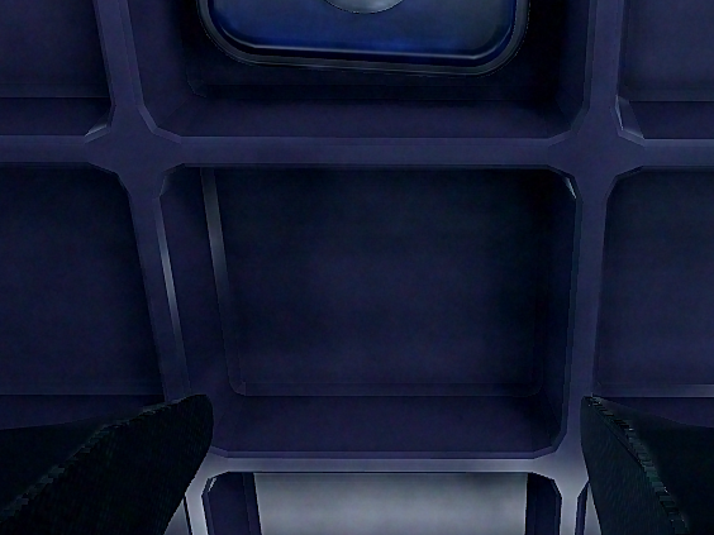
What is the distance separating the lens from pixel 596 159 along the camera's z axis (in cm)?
13.2

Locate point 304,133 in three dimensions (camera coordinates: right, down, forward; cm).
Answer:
(-0.8, -2.1, 13.8)

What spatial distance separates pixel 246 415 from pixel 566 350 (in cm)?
6.5

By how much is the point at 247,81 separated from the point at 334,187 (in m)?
0.023

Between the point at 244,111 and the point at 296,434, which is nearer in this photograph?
the point at 244,111

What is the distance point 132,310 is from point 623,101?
3.95 inches

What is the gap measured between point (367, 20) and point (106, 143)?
0.045 metres

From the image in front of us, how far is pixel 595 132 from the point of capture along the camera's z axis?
0.130 m

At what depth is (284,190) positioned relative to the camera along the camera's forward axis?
0.159m

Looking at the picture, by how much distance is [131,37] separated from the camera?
0.133 meters

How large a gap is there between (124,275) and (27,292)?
2.0 cm

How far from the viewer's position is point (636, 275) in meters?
0.158

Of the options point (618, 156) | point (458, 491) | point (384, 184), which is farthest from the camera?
point (458, 491)

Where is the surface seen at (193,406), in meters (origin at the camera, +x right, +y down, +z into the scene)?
(-0.022, 0.019, 0.121)

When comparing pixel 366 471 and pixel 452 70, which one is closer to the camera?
pixel 452 70

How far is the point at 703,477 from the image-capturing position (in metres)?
0.075

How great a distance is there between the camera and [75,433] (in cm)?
9.5

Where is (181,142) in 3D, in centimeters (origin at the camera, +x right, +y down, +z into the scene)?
(-2.7, -1.9, 13.9)

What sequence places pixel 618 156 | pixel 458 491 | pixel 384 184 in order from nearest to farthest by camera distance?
pixel 618 156 < pixel 384 184 < pixel 458 491

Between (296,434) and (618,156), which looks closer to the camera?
(618,156)

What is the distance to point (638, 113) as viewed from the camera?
0.138m

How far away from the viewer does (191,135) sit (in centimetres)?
13.9
